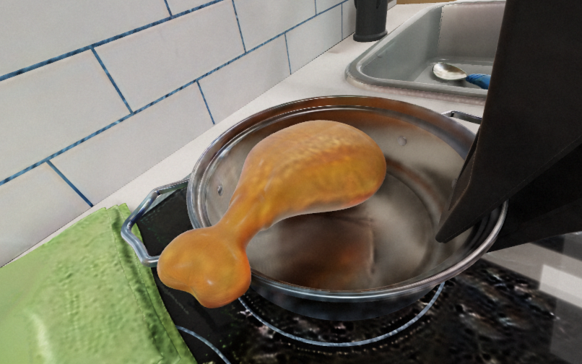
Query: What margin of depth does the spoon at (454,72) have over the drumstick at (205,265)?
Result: approximately 0.286 meters
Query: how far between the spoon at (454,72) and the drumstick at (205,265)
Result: approximately 0.390 meters
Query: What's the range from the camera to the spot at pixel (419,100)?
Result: approximately 0.185 meters
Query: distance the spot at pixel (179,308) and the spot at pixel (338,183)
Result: approximately 0.074 meters
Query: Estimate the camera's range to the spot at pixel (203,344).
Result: approximately 0.083 meters
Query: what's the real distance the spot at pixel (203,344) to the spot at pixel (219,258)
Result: approximately 0.053 meters
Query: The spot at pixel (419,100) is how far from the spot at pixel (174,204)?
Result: approximately 0.173 meters
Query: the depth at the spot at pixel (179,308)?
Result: approximately 0.094 meters
